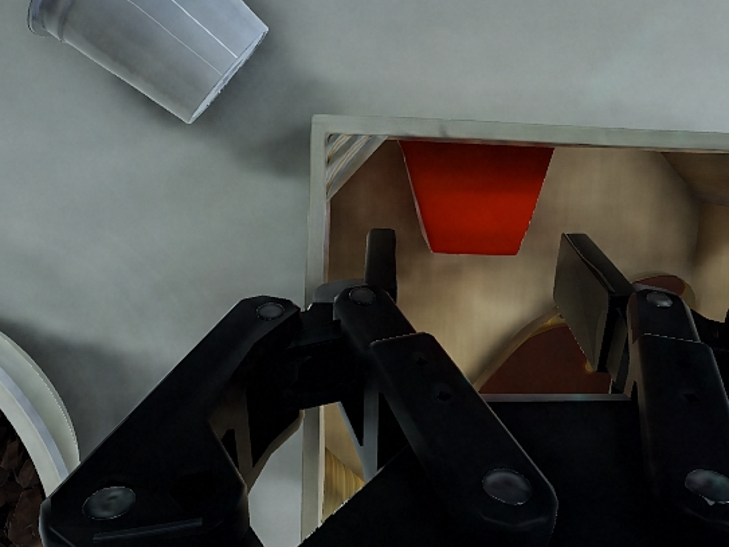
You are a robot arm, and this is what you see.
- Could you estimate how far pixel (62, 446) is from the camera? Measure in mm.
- I'd say 182 millimetres.
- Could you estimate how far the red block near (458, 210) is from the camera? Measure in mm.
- I'd say 157 millimetres.
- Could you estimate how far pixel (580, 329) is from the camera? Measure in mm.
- I'd say 148 millimetres.
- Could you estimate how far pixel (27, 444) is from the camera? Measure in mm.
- I'd say 159 millimetres.
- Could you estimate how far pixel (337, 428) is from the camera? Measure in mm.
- I'd say 212 millimetres.
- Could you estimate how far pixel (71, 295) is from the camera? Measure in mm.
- I'd say 207 millimetres.
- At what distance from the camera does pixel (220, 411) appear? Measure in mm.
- Somewhere near 94 millimetres.
